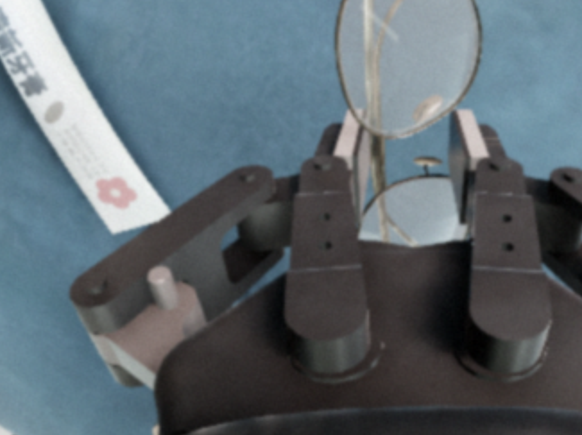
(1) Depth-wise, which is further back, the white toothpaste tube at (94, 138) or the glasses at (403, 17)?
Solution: the white toothpaste tube
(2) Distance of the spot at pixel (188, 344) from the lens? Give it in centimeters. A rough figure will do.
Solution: 8 cm
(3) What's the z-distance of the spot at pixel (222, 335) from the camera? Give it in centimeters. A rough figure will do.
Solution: 8 cm
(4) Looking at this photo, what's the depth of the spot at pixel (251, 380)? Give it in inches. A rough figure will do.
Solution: 3 in
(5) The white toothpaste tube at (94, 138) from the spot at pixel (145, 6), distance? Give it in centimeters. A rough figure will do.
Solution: 7 cm
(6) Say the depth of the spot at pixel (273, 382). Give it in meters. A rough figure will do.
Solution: 0.07 m
